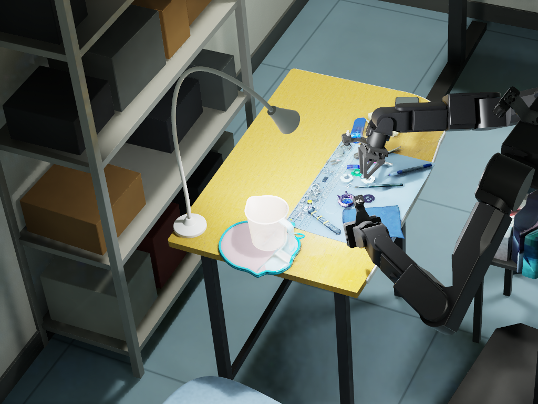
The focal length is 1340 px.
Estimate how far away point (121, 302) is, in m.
4.46
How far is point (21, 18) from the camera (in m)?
3.86
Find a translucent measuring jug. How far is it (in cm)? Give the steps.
Pixel: (270, 210)
Opposite edges: (263, 195), (276, 249)
Apparent size = √((276 − 263)² + (249 − 195)²) = 56 px
Physical size ≈ 16.1 cm
Distance = focal length × physical size / apparent size = 1340 × 16.1 / 56 = 385.3 cm
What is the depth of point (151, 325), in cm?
474.7
